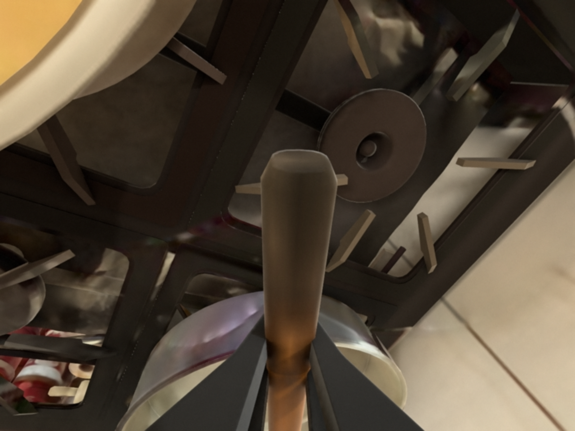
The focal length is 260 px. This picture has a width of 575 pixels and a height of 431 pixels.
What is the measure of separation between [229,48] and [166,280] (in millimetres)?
215

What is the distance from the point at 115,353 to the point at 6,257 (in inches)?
5.80

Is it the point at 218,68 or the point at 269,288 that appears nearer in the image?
the point at 269,288

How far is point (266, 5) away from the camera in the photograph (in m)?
0.174

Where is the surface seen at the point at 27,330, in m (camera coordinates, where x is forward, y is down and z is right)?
(1.056, 0.459, -1.038)

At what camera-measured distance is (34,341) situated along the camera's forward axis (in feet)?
0.861

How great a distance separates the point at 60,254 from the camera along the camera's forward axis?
0.752 ft

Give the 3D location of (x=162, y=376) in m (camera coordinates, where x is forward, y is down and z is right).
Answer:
(0.219, 0.134, -0.104)

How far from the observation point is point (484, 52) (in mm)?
209

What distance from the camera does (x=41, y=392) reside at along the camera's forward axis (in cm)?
90.5

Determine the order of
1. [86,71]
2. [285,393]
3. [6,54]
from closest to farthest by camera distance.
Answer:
[86,71], [285,393], [6,54]

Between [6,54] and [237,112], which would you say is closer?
[6,54]

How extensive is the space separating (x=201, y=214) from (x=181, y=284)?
0.086 metres

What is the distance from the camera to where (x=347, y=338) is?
0.784ft

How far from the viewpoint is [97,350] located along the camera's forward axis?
0.948 ft

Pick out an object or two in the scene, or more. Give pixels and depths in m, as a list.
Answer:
- stove burner [352,130]: 0.256 m
- wooden spoon [302,229]: 0.055 m

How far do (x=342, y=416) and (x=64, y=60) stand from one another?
0.097 meters

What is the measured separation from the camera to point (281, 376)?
9.0cm
